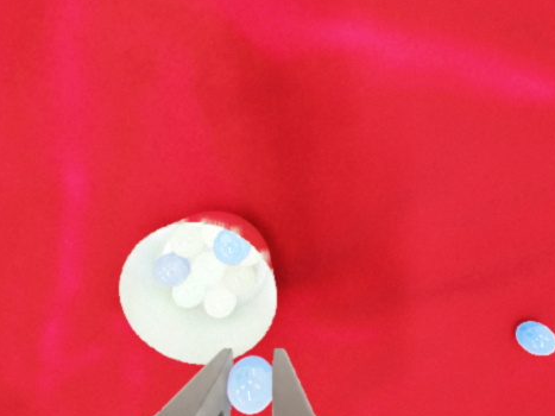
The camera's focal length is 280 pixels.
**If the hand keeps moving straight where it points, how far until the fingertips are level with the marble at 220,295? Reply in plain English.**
Projected onto the approach axis, the distance from the fingertips to the marble at 220,295 comes to 3 cm.

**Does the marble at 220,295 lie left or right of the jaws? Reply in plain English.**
The marble at 220,295 lies to the gripper's left.

